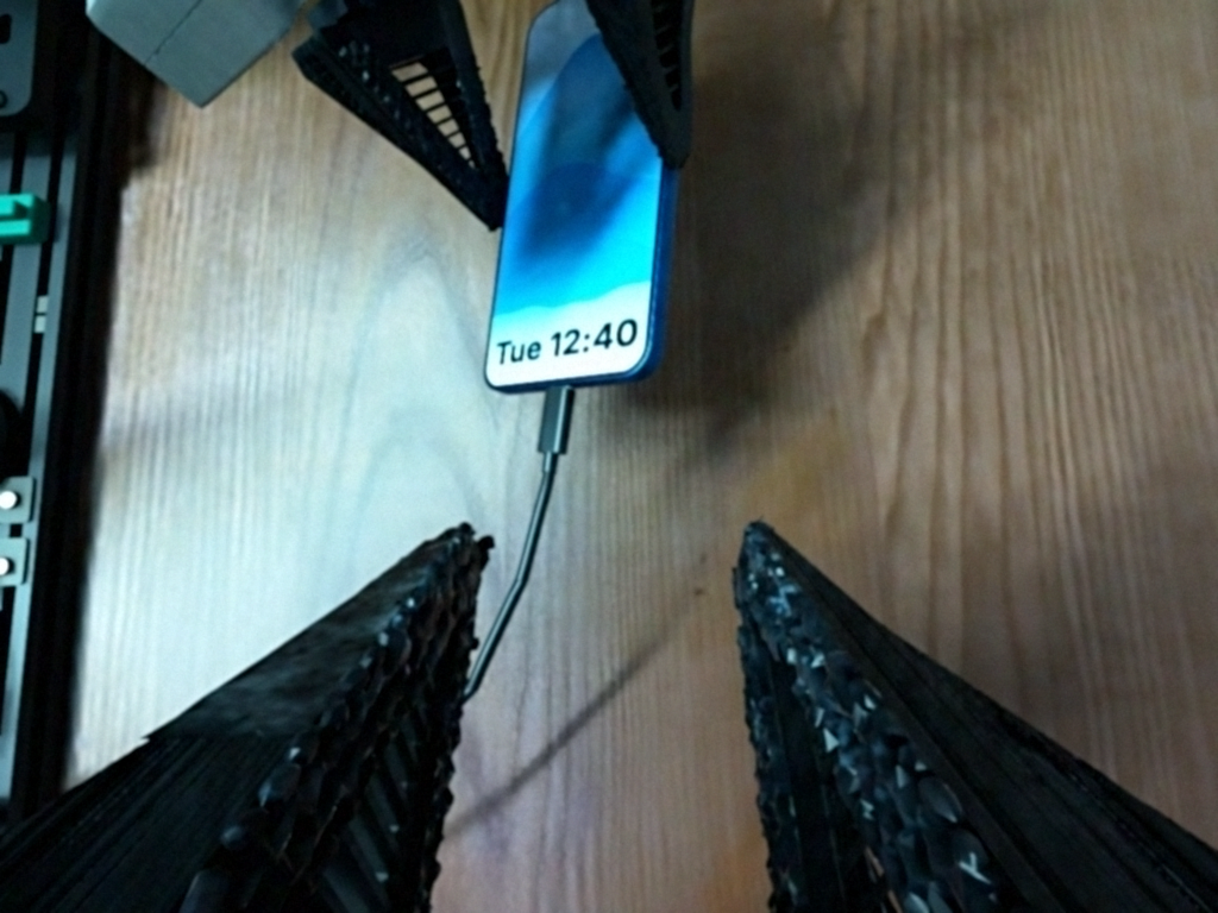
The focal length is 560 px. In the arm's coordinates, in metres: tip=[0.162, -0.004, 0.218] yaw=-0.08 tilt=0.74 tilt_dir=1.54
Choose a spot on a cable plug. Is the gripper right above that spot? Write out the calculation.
Cable plug: at (551, 420)
Where the gripper would land: (621, 540)
Gap right in the image ≈ -0.022 m
Gap up in the image ≈ 0.040 m
Image right, in the arm's axes = (cos(yaw), sin(yaw)) = (cos(-0.08), sin(-0.08)) = (0.997, -0.080)
Image up, in the arm's axes = (-sin(yaw), cos(yaw)) = (0.080, 0.997)
Move = gap right · image right + gap up · image up = -0.022 · (0.997, -0.080) + 0.040 · (0.080, 0.997) = (-0.019, 0.042) m
Goal = tip + move = (0.162, -0.004) + (-0.019, 0.042) = (0.143, 0.038) m
Distance to move = √((-0.019)² + 0.042²) = 0.046 m
Lined up (within 0.02 m)? 0.046 ≥ 0.02, so no
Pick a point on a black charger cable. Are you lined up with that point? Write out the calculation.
Black charger cable: at (508, 614)
Where the gripper would land: (621, 540)
Gap right in the image ≈ -0.034 m
Gap up in the image ≈ -0.022 m
Image right, in the arm's axes = (cos(yaw), sin(yaw)) = (cos(-0.08), sin(-0.08)) = (0.997, -0.080)
Image up, in the arm's axes = (-sin(yaw), cos(yaw)) = (0.080, 0.997)
Move = gap right · image right + gap up · image up = -0.034 · (0.997, -0.080) + (-0.022) · (0.080, 0.997) = (-0.036, -0.019) m
Goal = tip + move = (0.162, -0.004) + (-0.036, -0.019) = (0.126, -0.023) m
Distance to move = √((-0.036)² + (-0.019)²) = 0.041 m
Lined up (within 0.02 m)? 0.041 ≥ 0.02, so no
